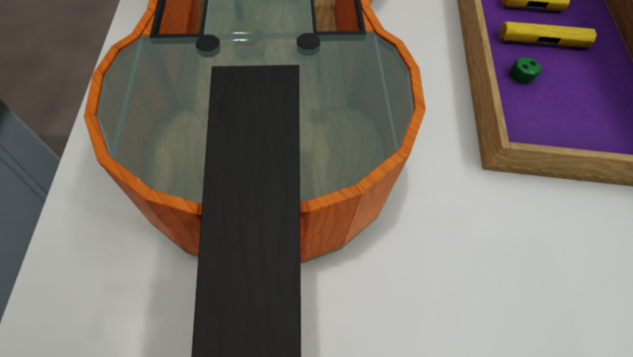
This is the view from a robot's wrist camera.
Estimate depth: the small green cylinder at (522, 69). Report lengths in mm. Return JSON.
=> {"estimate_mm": 223}
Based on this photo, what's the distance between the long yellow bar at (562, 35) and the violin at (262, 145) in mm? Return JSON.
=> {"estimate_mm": 219}
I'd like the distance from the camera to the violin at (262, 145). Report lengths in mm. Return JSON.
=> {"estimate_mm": 125}
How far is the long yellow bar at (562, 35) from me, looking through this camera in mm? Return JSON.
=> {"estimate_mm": 239}
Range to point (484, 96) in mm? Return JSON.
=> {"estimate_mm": 212}
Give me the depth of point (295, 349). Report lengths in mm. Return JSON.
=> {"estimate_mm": 96}
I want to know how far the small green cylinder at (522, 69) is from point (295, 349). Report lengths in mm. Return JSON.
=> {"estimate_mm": 207}
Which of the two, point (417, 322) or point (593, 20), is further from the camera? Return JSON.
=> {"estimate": "point (593, 20)"}
